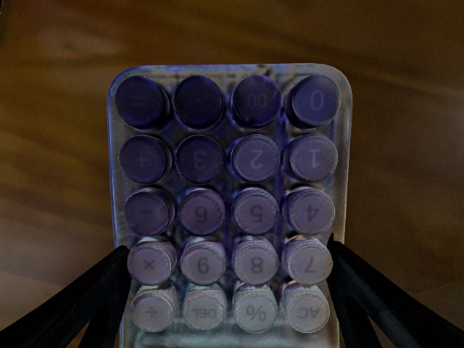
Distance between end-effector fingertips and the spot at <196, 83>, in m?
Looks like 0.067 m.
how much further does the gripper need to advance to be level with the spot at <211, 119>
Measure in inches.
Approx. 0.5 in.
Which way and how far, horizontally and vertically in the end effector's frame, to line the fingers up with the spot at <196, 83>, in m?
The gripper should go 0.011 m to the left and 0.063 m up.
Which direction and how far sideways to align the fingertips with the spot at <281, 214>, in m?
0.022 m to the right.
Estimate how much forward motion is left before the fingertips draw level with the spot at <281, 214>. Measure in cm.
Looks like 0.8 cm.
